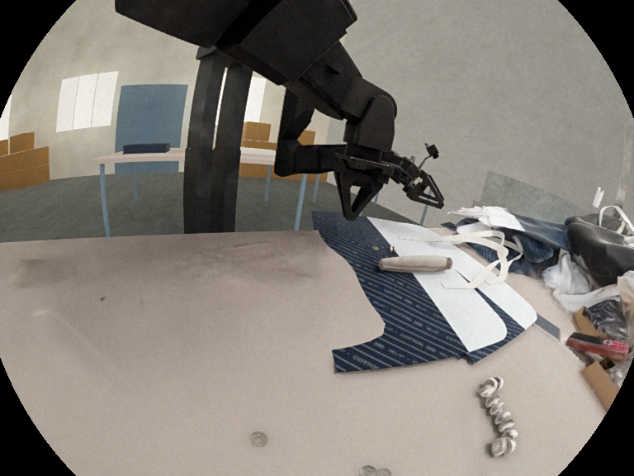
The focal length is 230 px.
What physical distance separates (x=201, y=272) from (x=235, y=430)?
0.698 ft

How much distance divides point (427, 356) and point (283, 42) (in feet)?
1.026

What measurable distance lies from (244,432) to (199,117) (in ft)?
1.968

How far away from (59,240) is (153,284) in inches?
10.85

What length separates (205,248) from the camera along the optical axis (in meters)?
0.343

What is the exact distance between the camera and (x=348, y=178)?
32.6 cm

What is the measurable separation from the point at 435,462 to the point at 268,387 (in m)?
0.145

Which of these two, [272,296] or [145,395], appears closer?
[145,395]

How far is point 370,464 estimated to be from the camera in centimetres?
10.2

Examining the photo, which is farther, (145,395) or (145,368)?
(145,368)

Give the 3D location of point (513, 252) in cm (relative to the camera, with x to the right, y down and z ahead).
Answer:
(58.5, 4.3, 52.3)

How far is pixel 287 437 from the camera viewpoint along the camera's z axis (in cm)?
11.8

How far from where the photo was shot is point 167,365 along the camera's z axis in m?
0.146

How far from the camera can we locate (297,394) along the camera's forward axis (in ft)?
0.506

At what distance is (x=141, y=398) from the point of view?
4.29 inches

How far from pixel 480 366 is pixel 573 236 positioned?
22.45 inches

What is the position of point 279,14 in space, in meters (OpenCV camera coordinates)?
(-0.026, -0.155, 0.108)

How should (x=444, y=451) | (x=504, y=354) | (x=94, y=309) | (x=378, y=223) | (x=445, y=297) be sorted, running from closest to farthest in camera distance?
(x=444, y=451) < (x=94, y=309) < (x=504, y=354) < (x=445, y=297) < (x=378, y=223)

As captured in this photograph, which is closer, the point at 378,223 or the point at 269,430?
the point at 269,430

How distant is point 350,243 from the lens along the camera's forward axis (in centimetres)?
45.5

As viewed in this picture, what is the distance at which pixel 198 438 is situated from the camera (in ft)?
0.327

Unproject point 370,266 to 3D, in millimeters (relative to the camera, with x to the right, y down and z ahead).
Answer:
(88, 47, 376)

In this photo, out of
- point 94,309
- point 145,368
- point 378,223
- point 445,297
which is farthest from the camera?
point 378,223
